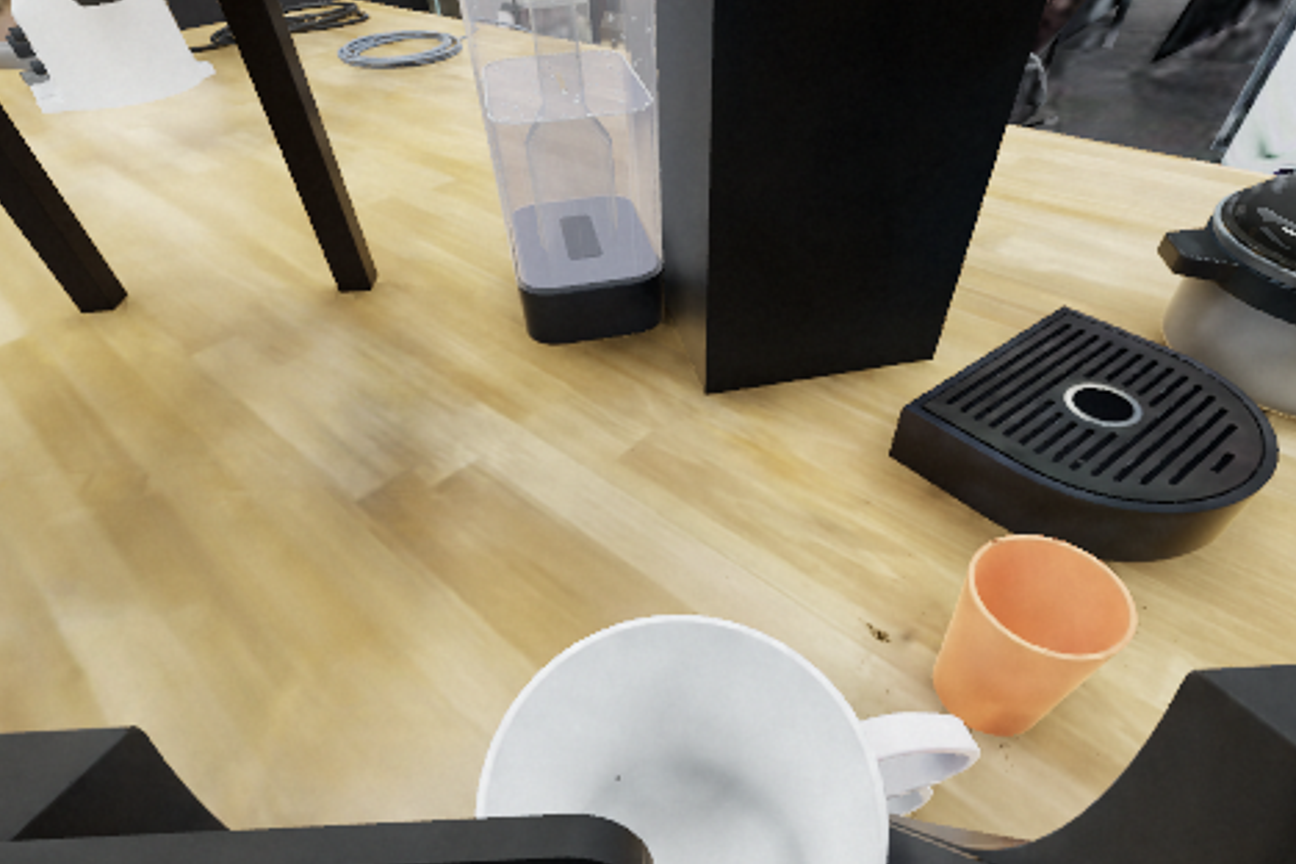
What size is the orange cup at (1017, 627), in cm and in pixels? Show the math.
Actual span ≈ 6.2 cm
Edges: (938, 695), (1098, 559)
Apparent span = √((1098 − 938)² + (695 − 559)²) = 210 px
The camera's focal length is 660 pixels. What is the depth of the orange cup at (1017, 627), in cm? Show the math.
Depth = focal length × actual span ÷ apparent span = 660 × 6.2 ÷ 210 = 19.5 cm
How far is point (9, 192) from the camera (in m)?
0.36
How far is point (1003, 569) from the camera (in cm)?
19.9
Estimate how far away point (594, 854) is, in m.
0.04
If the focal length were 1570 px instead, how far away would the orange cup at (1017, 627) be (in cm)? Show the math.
Depth = focal length × actual span ÷ apparent span = 1570 × 6.2 ÷ 210 = 46.4 cm
